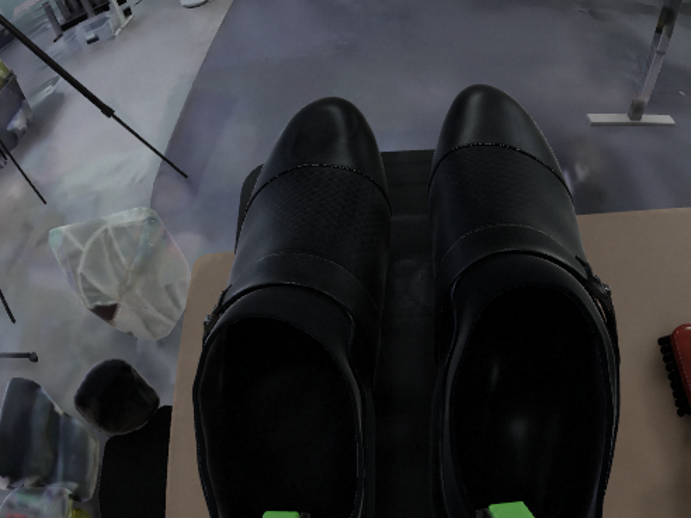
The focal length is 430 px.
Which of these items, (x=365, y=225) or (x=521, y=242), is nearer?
(x=521, y=242)

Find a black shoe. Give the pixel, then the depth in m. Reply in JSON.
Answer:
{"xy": [299, 458], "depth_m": 0.192}

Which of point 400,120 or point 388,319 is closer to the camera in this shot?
point 388,319

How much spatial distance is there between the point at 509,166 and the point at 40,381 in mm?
1811

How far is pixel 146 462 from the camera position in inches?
28.97

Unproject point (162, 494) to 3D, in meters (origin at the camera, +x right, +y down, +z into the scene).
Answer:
(-0.360, 0.453, 0.696)

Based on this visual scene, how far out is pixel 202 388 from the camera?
0.540 feet

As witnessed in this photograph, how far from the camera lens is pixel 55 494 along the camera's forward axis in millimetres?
930

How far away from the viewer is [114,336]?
4.666 feet

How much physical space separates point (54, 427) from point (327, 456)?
1360 millimetres

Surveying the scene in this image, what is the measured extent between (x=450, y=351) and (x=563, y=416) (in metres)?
0.079

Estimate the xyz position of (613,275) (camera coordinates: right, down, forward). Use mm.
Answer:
(239, 14, 334)

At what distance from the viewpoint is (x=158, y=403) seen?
72.5cm

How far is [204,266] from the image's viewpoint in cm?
40.6

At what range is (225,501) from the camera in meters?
0.170

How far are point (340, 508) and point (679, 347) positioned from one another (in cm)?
28.0

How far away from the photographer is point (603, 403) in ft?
0.500

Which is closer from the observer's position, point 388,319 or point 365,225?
point 365,225
